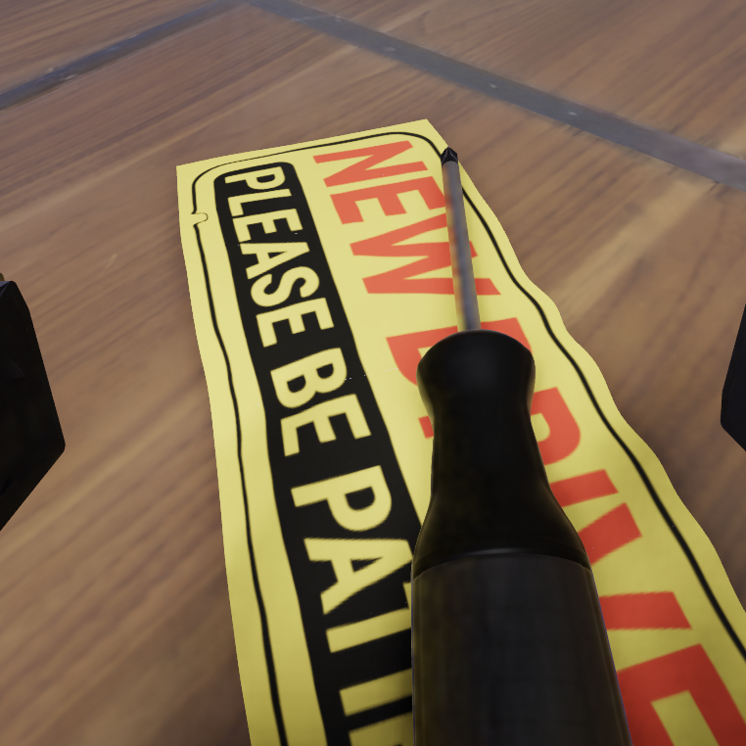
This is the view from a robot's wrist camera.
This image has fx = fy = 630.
> So is pixel column 432, row 121 left of the fingers, or right of them?
right
> how far forward must the claw go to be level with pixel column 432, row 121
[centimetres]
20.3
